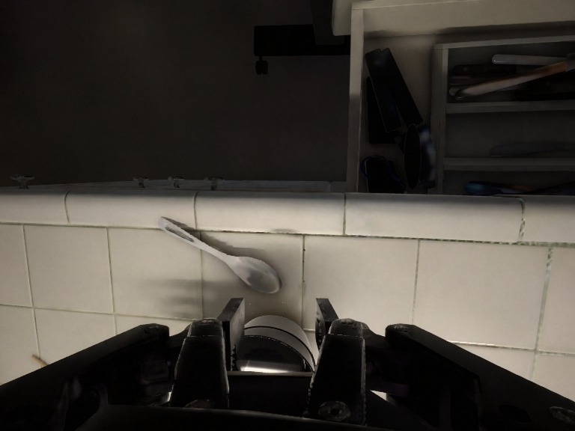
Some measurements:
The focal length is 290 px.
How far off is the point at (x=496, y=27) from whoever took this picture? -> 387 mm
How far off is the knife at (x=473, y=91) from whoever took this picture? -> 390 mm
How far off is the black utensil at (x=421, y=143) from whoever took this picture? -> 404 mm
